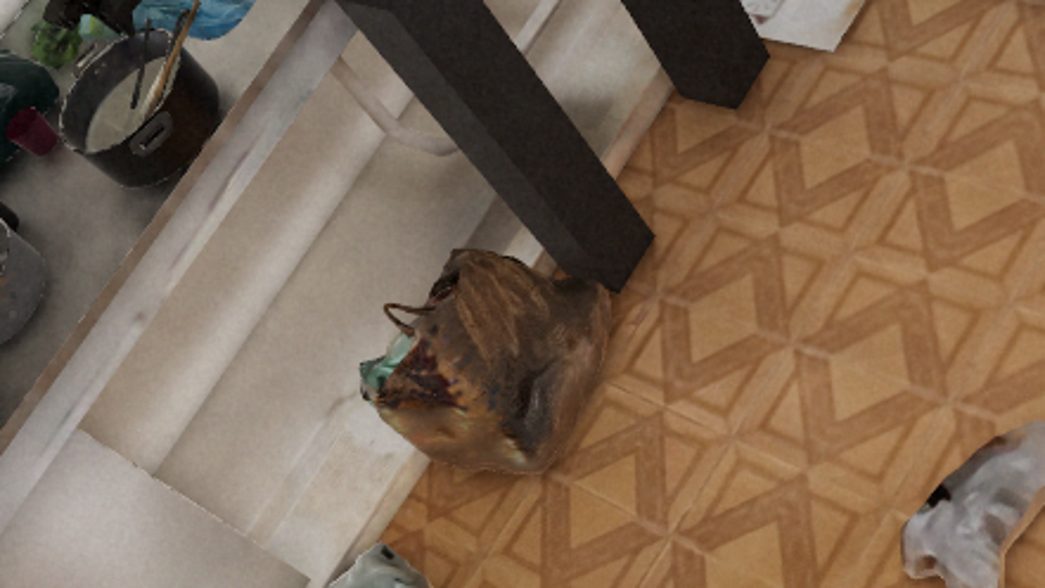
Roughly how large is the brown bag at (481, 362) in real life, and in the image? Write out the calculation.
Real size ≈ 41.9 cm
Edge pixels: (440, 464), (523, 261)
Size in pixels = √((523 - 440)² + (464 - 261)²) = 219 px
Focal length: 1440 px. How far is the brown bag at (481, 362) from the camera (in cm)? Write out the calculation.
Distance = focal length × real size / size in pixels = 1440 × 41.9 / 219 = 275.5 cm
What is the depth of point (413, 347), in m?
2.552
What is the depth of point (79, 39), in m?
2.623
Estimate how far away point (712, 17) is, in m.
2.776
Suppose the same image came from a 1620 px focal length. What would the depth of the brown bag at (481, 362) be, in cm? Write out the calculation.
Distance = focal length × real size / size in pixels = 1620 × 41.9 / 219 = 309.9 cm
